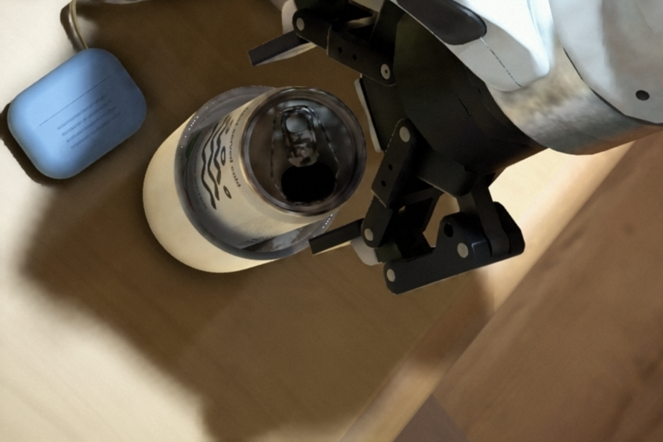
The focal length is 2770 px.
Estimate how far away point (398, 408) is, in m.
1.302
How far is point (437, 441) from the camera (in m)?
2.105
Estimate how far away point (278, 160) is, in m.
1.143
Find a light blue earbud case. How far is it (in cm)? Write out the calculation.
Position in the image: (104, 108)
Opposite edges: (23, 151), (129, 75)
Size in pixels = sqrt((129 - 23)**2 + (151 - 75)**2) = 130 px
Real size ~ 5.9 cm
Depth = focal length * real size / size in pixels = 2770 * 5.9 / 130 = 125.7 cm
